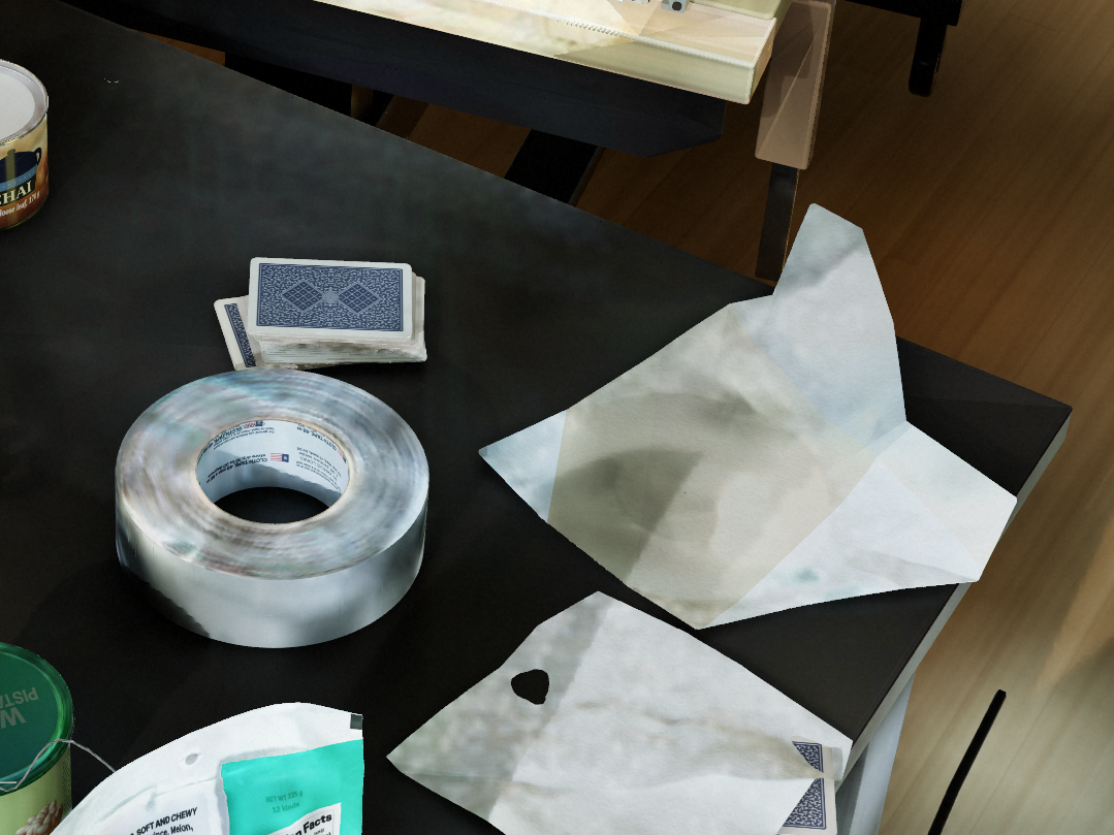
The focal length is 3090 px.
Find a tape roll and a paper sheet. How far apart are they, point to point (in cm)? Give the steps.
Tape roll: at (164, 460), depth ≈ 152.4 cm
Paper sheet: at (770, 407), depth ≈ 165.2 cm
Gap in the image plane ≈ 31.3 cm
Depth gap = 165.2 − 152.4 = 12.8 cm
Distance = √(gap in the image plane² + depth gap²) = √(31.3² + 12.8²) = 33.8 cm
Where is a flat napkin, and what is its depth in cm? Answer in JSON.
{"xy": [666, 769], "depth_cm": 143.7}
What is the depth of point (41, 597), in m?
1.512
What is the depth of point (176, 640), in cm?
149.6
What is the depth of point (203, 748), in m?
1.181
